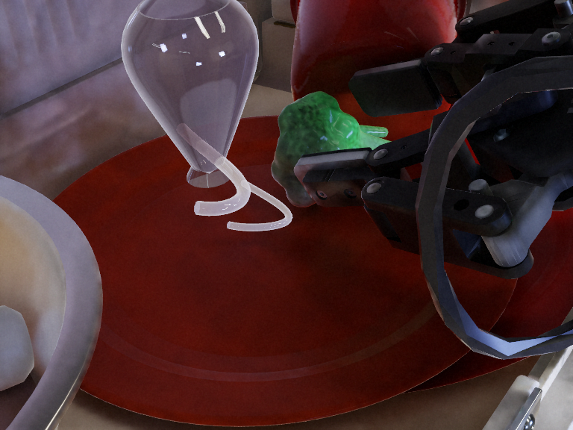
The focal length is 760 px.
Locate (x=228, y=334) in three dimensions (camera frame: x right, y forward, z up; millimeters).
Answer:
(-22, 293, -46)

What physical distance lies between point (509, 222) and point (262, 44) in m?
0.314

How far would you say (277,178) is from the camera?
1.119 ft

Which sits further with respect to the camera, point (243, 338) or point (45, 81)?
point (45, 81)

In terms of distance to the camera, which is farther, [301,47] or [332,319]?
[301,47]

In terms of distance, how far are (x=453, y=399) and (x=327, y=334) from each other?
0.172 feet

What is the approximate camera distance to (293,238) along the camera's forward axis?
341mm

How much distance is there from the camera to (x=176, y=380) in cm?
26.7

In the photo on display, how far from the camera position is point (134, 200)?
14.71 inches

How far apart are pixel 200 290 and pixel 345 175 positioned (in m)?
0.080

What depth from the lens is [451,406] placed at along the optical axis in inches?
10.33

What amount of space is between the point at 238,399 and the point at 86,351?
0.075 m

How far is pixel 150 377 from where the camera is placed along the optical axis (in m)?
0.269

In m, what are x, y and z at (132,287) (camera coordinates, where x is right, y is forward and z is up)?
(-0.065, 0.320, -0.031)

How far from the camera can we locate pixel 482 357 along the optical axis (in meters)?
0.271

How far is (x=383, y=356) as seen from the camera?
0.270 meters

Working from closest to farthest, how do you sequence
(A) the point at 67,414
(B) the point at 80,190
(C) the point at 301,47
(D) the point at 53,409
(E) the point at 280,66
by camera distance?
(D) the point at 53,409 → (A) the point at 67,414 → (C) the point at 301,47 → (B) the point at 80,190 → (E) the point at 280,66
